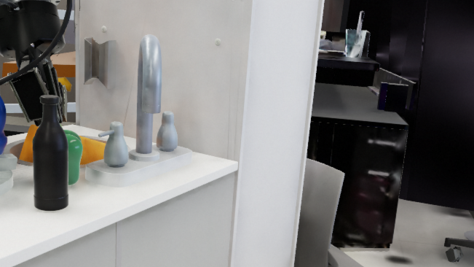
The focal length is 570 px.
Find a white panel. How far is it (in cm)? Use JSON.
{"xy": [77, 98], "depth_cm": 89.1}
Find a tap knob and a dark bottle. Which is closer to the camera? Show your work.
Tap knob: at (113, 157), depth: about 63.4 cm
Dark bottle: at (46, 198), depth: about 53.3 cm
Compare the depths: 53.3 < 63.4
Answer: dark bottle
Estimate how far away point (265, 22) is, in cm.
77.2
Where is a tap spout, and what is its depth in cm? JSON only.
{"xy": [151, 87], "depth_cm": 57.9}
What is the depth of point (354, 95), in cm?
208.3
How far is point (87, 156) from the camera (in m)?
0.69
